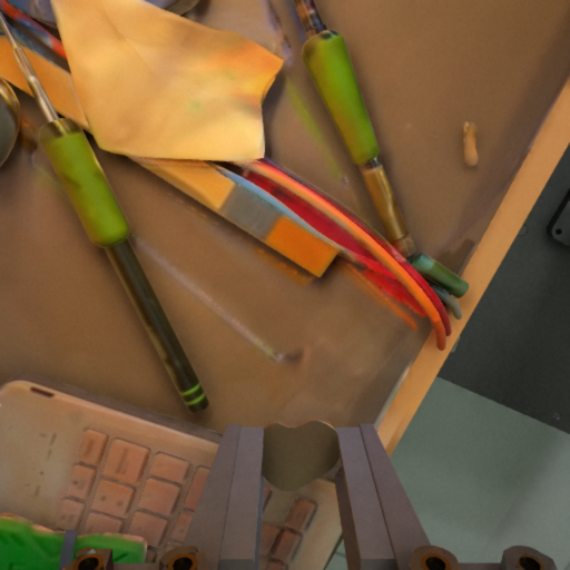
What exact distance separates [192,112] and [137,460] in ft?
0.432

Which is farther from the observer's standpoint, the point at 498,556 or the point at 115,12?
the point at 498,556

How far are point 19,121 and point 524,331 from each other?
55.0 cm

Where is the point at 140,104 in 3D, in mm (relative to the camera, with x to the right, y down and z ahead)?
(-46, -58, 160)

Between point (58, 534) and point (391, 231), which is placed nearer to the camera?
point (391, 231)

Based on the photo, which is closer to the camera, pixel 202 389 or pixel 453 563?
pixel 453 563

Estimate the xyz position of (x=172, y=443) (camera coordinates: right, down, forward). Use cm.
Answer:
(-4.4, 6.2, 19.5)

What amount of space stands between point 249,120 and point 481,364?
50.1 cm

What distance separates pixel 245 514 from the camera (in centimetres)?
12.5

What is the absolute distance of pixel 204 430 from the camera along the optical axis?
7.93 inches

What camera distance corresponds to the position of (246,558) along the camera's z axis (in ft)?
0.365

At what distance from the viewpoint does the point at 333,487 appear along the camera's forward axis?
203 mm

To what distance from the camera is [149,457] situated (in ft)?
0.645

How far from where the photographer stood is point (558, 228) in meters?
0.533

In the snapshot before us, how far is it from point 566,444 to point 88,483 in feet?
3.767

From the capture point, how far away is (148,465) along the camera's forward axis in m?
0.198

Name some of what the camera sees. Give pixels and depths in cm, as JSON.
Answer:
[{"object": "flat orange bar", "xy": [259, 217], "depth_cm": 17.5}, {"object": "short green cylinder", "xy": [455, 282], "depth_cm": 18.1}, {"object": "orange cable", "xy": [354, 232], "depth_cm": 16.7}, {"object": "pale yellow wipe", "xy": [163, 82], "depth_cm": 15.8}]

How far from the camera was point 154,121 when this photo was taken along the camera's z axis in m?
0.162
